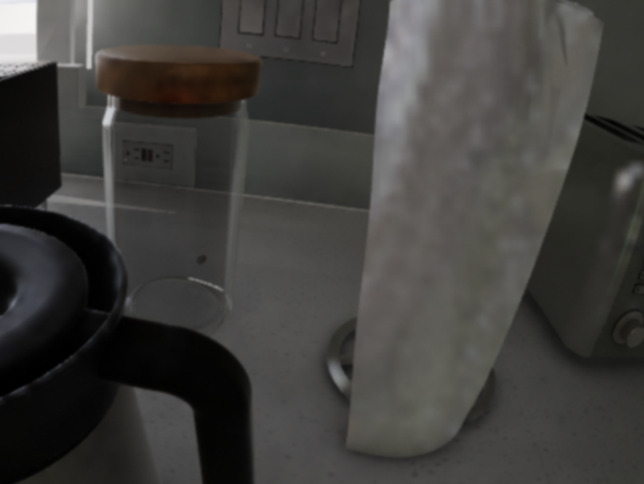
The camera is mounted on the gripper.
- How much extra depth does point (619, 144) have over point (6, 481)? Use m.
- About 0.281m
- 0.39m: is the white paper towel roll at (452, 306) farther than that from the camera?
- No
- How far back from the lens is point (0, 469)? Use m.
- About 0.105m
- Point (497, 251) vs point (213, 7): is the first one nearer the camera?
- Yes
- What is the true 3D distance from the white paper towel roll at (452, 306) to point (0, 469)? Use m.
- About 0.240m
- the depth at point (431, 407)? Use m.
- About 0.303m
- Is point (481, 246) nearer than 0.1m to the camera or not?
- No
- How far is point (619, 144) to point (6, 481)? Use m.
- About 0.475m
